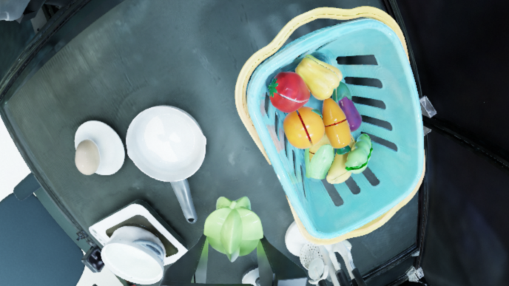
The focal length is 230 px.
### Should the TCP slide left or right to align with the round food near 86,148?
Left.

### Is the white pot near 134,256 higher or lower than the gripper's aim point in the wrist camera, and by what distance, in cm? Round it.
17 centimeters down.

### Fingertips to the green toy vegetable near 360,157: how far, in cm? Round it.
20 centimeters.

### Measure how far the white frying pan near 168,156 sits above or below the gripper's centerline in the wrist view. [cm] Round it.
5 centimeters up.

### Robot self-check: advance 20 centimeters in gripper direction; still short of the round food near 86,148?
No.

### Looking at the image, how far left or right of the fingertips is the white pot near 134,256, in cm? Round it.
19 centimeters to the left.

